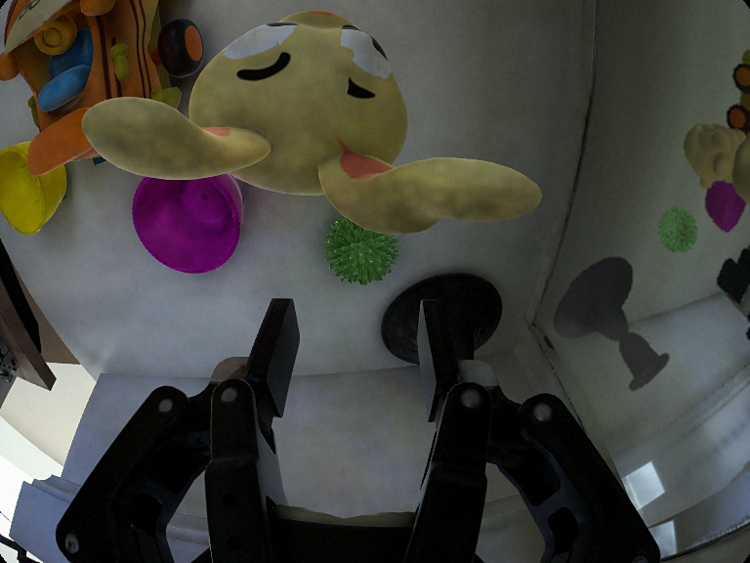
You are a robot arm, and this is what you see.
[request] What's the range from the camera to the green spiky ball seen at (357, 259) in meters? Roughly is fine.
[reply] about 0.16 m
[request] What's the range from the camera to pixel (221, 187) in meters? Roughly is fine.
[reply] about 0.12 m
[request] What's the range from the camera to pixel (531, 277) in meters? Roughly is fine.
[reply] about 0.22 m
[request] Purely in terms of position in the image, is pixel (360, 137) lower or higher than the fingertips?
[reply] higher
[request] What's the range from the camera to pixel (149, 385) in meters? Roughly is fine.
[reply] about 0.24 m
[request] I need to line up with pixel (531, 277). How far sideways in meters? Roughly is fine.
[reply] right: 0.12 m
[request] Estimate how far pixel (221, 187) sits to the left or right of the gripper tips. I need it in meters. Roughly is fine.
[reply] left: 0.06 m
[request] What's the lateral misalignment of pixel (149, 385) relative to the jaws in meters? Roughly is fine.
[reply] left: 0.21 m
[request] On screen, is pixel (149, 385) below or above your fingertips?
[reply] below
